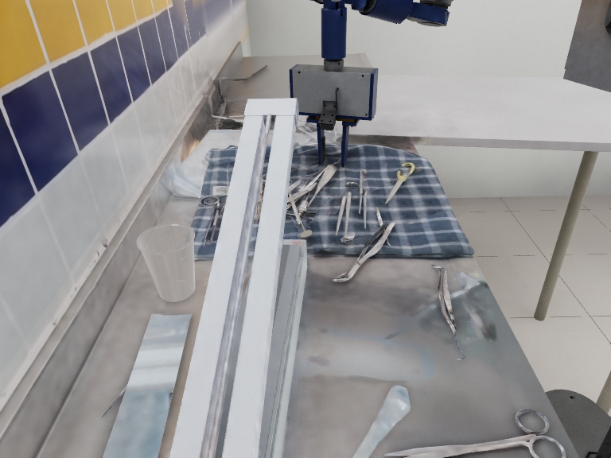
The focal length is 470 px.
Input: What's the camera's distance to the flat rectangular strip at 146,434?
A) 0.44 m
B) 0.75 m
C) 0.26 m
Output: A)
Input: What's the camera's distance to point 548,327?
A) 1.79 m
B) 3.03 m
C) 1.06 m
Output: A)
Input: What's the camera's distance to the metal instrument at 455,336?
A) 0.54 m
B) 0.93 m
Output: A)
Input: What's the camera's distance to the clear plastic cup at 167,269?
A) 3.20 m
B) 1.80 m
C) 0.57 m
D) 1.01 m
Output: C)
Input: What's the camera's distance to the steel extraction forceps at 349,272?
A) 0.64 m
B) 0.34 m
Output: A)
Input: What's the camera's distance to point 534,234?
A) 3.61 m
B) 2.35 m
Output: B)
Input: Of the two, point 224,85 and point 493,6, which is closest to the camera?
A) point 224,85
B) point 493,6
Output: A)
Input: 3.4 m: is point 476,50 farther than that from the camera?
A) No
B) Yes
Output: A)
